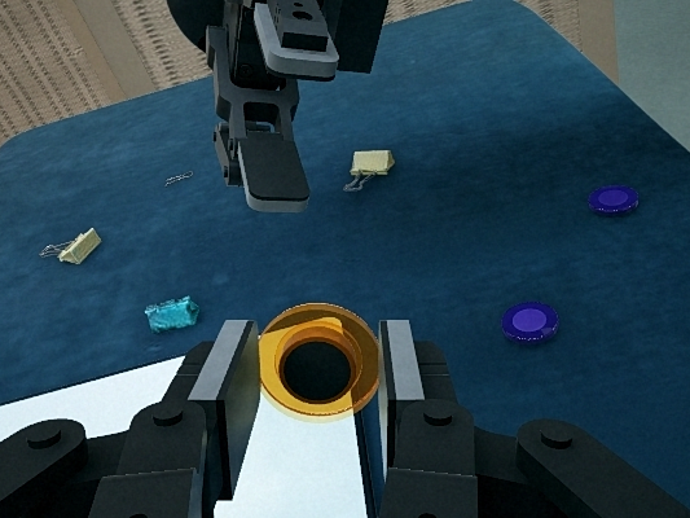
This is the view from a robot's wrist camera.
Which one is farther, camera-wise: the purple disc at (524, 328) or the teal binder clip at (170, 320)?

The teal binder clip.

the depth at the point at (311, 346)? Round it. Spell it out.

Fifteen centimetres.

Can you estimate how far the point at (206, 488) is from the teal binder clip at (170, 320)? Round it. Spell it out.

Thirty-four centimetres.

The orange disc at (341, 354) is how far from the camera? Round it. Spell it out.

Fifteen centimetres.

